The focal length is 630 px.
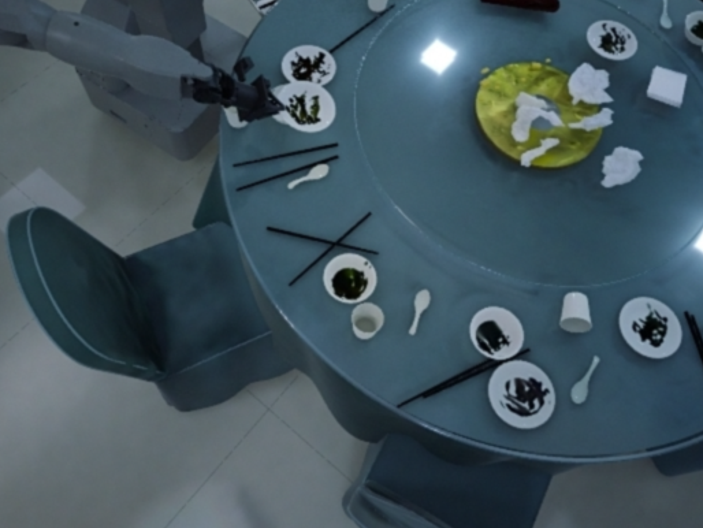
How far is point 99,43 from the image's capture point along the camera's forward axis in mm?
1252

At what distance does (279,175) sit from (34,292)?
59.9 cm

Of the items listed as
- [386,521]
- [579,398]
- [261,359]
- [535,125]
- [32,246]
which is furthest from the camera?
[261,359]

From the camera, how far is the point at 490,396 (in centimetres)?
133.9

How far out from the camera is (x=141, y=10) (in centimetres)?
195.1

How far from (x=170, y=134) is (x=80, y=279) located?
966 millimetres

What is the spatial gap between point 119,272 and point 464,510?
105.1 cm

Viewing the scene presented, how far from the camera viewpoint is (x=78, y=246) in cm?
144.5

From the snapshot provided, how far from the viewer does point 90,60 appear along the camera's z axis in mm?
1267

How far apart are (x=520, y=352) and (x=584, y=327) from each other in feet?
0.53

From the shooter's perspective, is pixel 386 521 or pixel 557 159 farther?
pixel 557 159

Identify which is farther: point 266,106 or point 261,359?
point 261,359

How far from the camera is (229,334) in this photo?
1.69 metres

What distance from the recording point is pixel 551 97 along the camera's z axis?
1.66m

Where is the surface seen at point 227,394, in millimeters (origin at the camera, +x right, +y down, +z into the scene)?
(-392, 412, 2012)

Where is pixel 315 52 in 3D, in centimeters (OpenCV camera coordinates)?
(-9.8, -57.0, 168.0)

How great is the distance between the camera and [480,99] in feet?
5.37

